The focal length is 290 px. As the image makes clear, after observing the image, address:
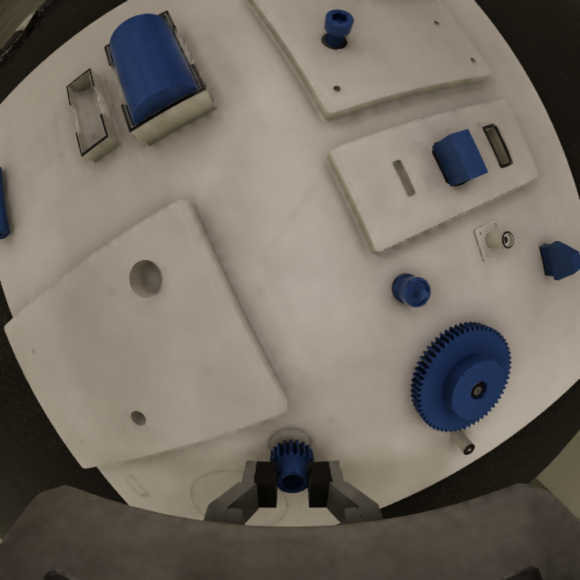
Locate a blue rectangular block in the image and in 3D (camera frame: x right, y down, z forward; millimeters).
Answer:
(468, 165), at (75, -52, 101)

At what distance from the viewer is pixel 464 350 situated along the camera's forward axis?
12.8 centimetres

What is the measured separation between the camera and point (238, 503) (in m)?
0.095

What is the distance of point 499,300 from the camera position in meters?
0.134

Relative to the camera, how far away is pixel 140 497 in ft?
0.499

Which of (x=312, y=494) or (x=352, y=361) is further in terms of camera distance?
(x=352, y=361)

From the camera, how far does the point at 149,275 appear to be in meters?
0.131

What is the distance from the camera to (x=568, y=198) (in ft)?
0.413

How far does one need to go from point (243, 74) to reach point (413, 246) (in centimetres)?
11.9

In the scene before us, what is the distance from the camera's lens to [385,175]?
0.118 metres

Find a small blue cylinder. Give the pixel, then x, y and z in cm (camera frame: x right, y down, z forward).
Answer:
[335,31], at (2.0, -11.4, 9.4)

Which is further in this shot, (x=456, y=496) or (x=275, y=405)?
(x=456, y=496)

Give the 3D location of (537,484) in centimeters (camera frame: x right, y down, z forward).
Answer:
(77.6, 60.9, 54.2)

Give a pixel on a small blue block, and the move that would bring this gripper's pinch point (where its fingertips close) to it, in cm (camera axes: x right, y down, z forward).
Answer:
[561,267], offset (15.0, -10.0, -1.1)

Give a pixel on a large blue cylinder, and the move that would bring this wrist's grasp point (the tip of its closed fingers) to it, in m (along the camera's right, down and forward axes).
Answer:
(164, 69), offset (-0.053, -0.178, -0.037)

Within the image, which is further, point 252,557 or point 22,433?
point 22,433

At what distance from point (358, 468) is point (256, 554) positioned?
10.2cm

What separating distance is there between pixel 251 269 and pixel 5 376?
22.2 cm

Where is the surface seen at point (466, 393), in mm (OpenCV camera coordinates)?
(86, 51, 120)

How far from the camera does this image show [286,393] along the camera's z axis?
139 millimetres

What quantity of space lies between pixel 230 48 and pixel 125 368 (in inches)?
6.74
